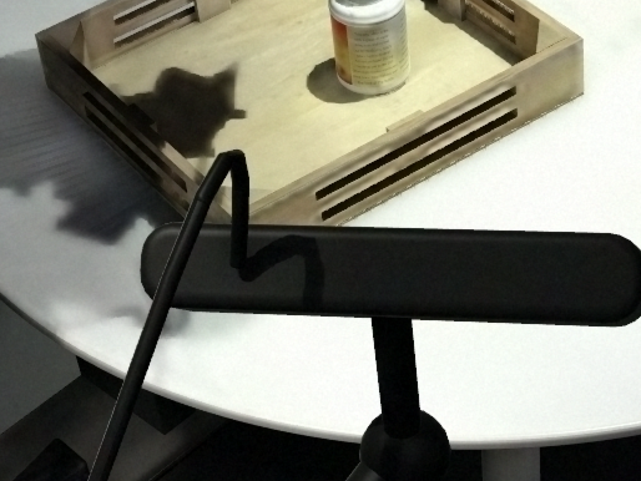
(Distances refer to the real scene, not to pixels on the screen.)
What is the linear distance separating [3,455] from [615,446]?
2.660ft

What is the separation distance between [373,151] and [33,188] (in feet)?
0.85

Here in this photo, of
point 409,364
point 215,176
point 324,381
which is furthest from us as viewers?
point 324,381

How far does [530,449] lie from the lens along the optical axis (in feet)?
6.26

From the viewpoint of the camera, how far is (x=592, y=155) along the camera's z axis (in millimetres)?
1445

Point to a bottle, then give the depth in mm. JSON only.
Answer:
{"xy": [361, 36], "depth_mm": 1477}

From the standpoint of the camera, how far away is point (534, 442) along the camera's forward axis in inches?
49.44

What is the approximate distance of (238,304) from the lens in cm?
70.3

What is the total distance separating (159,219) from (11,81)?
0.21 m

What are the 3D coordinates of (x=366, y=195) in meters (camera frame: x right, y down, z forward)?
(0.032, -0.032, 1.416)

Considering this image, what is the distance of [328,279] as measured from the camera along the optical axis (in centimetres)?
69.5

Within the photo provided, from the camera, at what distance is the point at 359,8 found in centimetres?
146.9

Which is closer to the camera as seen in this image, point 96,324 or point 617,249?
point 617,249

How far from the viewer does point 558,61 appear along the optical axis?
1459 millimetres

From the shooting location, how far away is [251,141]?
148.8cm

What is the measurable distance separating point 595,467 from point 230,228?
1.96m

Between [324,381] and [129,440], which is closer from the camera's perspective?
[324,381]

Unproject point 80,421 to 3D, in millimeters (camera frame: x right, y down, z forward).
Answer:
(-325, 246, 2764)
